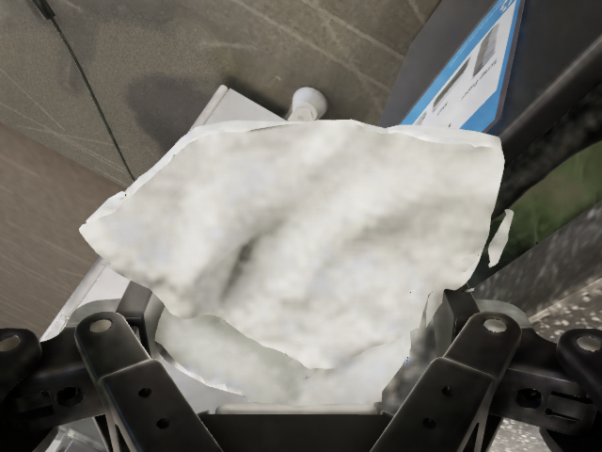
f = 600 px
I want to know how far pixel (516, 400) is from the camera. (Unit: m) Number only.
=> 0.134
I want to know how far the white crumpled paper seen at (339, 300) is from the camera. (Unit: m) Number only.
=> 0.142
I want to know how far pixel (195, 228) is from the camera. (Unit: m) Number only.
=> 0.126
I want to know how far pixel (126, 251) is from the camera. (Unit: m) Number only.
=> 0.122
